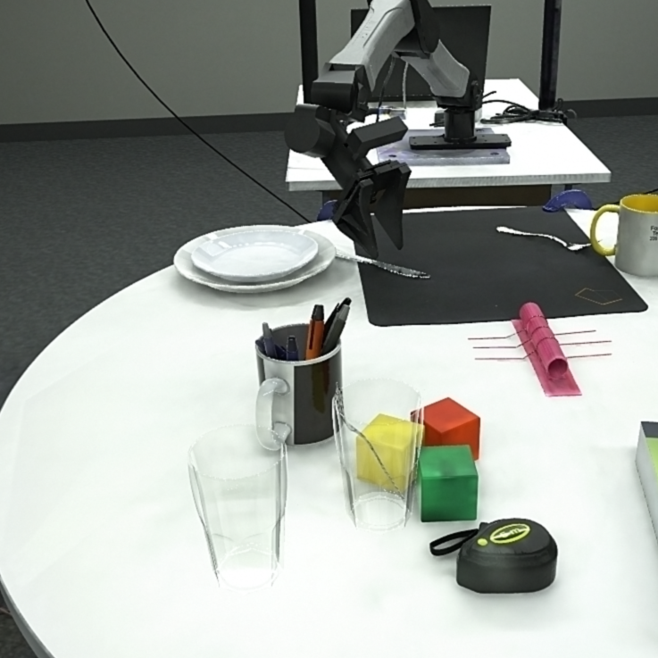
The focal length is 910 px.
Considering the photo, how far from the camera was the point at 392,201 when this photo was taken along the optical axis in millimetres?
1331

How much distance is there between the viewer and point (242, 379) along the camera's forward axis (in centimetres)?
106.7

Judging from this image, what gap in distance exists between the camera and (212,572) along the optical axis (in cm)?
77.4

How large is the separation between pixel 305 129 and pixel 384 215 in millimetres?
183

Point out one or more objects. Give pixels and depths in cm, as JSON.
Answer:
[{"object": "black tape measure", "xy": [509, 541], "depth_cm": 73.7}, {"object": "white plate", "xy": [236, 251], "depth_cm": 138.7}, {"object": "empty clear glass", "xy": [238, 484], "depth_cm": 68.7}]

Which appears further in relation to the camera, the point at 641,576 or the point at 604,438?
the point at 604,438

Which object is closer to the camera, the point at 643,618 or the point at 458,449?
the point at 643,618

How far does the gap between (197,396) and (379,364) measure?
0.219 meters

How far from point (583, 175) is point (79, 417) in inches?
42.00

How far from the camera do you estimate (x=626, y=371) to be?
3.438ft

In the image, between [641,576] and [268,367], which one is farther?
[268,367]

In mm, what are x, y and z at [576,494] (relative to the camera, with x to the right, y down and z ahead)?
(230, 153, 849)

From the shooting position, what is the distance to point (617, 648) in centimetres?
68.2

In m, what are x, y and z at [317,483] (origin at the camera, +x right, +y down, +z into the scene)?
(-0.011, 0.148, 0.880)

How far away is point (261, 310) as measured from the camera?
4.058ft

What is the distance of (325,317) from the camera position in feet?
3.966

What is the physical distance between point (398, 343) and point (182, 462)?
1.109ft

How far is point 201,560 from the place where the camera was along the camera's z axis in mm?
789
